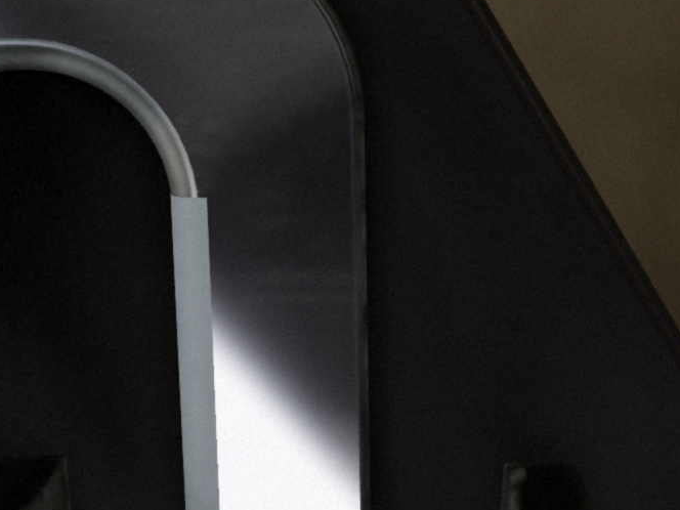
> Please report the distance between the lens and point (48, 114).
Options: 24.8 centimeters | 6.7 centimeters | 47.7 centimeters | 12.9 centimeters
12.9 centimeters
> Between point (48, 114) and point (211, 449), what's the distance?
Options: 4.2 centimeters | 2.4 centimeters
4.2 centimeters
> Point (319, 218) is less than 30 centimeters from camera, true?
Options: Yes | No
Yes
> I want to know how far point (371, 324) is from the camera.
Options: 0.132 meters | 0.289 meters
0.132 meters
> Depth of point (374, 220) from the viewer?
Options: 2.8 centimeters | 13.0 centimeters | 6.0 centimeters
13.0 centimeters
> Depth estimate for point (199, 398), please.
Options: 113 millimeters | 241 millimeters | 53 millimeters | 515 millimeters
113 millimeters
